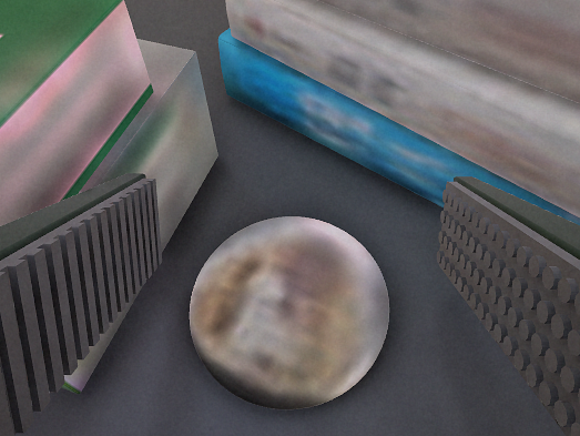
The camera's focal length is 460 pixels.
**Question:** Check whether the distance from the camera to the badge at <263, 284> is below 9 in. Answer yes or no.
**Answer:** yes

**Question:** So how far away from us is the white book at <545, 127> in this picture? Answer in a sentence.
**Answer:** I'd estimate 4.5 in.

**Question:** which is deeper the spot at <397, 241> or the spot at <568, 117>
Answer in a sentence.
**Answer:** It would be the spot at <397, 241>.

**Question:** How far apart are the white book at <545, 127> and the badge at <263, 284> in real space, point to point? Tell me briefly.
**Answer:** Approximately 3.4 in.

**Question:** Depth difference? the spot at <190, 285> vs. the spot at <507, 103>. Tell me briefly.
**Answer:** Roughly 1.2 in farther from the camera.

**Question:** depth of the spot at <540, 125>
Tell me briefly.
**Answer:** Around 4.5 in.

